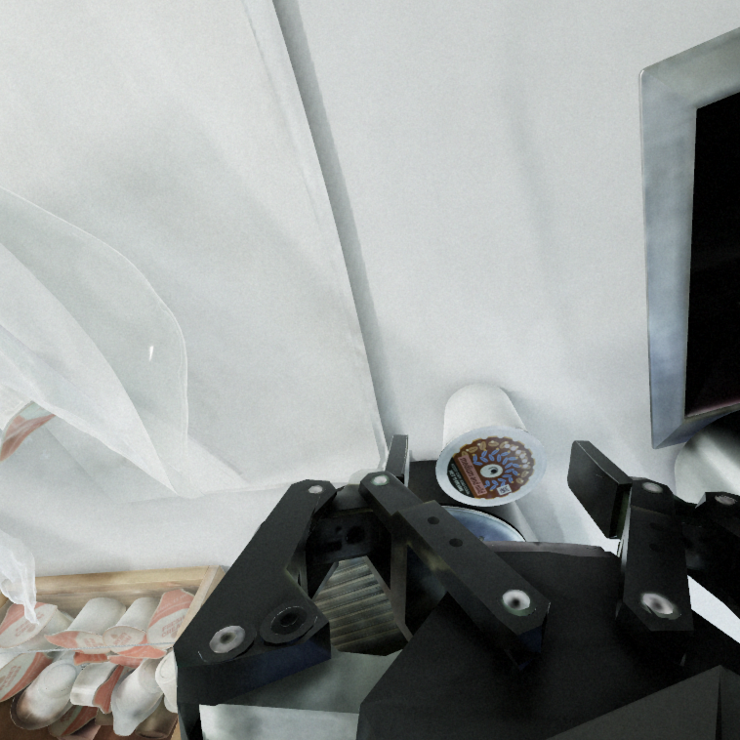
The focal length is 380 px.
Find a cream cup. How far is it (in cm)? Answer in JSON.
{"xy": [103, 680], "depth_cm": 27.4}
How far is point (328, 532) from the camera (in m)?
0.107
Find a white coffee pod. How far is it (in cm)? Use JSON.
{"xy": [492, 465], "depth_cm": 16.9}
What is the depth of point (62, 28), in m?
0.120
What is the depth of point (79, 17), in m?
0.119
